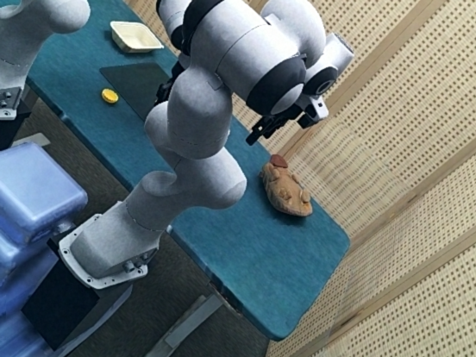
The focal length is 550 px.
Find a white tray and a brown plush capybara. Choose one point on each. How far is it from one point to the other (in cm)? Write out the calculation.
White tray: pixel (127, 37), depth ≈ 193.7 cm
Brown plush capybara: pixel (282, 186), depth ≈ 178.7 cm
Offset across the image ≈ 76.3 cm
Depth offset = 193.7 - 178.7 = 15.0 cm
Total distance = sqrt(offset across the image^2 + depth offset^2) = sqrt(76.3^2 + 15.0^2) = 77.8 cm
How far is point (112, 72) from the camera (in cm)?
174.5
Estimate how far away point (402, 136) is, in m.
2.132
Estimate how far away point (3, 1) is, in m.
1.615
